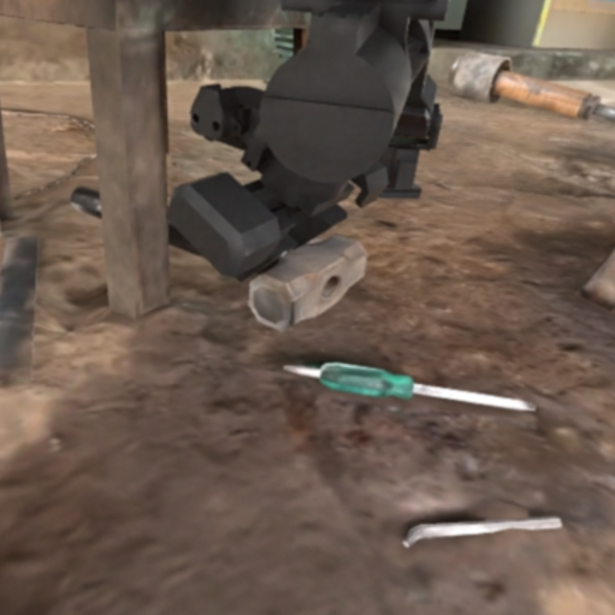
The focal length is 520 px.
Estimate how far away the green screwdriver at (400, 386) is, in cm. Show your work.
True size ≈ 16.4 cm
Edges: (283, 367), (535, 409)
Apparent size = √((535 − 283)² + (409 − 367)²) = 255 px
Distance from the camera = focal length × true size / apparent size = 520 × 16.4 / 255 = 33.4 cm
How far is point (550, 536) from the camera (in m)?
0.26
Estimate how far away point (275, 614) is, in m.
0.23
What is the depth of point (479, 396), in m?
0.34
